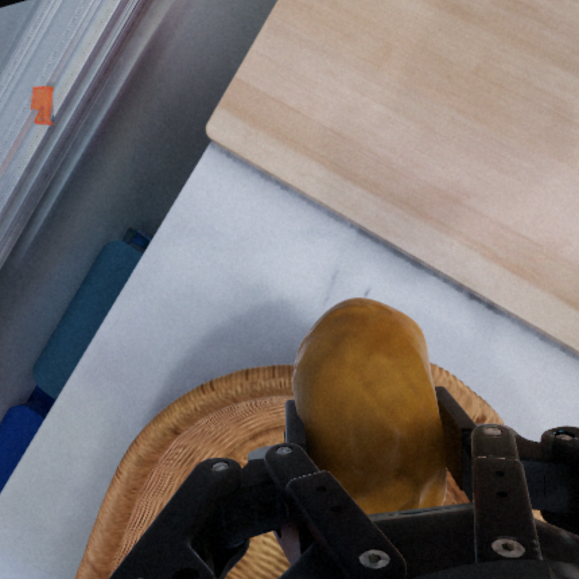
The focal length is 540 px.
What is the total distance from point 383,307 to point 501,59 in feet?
0.726

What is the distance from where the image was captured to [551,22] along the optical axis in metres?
0.331

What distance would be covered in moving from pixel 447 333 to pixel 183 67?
57.1 cm

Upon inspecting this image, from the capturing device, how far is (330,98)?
1.148ft

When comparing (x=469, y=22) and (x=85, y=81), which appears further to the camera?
(x=85, y=81)

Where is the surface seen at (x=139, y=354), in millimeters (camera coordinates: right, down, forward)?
(-108, 47, 385)

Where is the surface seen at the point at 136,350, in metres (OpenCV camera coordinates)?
(-0.110, 0.044, 0.386)

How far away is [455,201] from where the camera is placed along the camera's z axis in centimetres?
33.6

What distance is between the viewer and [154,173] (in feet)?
2.737

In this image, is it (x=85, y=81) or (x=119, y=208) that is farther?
(x=119, y=208)

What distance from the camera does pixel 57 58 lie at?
46.8 centimetres

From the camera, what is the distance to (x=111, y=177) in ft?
2.412

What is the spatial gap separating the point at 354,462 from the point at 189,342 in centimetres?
23.4

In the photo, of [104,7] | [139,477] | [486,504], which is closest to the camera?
[486,504]

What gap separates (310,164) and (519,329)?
169 mm

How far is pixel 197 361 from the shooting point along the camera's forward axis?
14.91 inches

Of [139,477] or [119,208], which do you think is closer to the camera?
[139,477]

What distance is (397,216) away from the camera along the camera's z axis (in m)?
0.341

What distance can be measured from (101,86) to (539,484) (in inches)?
19.90

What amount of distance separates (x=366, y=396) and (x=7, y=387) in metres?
0.778

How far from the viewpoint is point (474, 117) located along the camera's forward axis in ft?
1.102

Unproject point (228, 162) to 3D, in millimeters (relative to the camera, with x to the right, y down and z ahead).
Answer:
(-43, -89, 379)

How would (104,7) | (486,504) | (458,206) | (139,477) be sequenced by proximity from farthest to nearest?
(104,7) > (458,206) > (139,477) > (486,504)
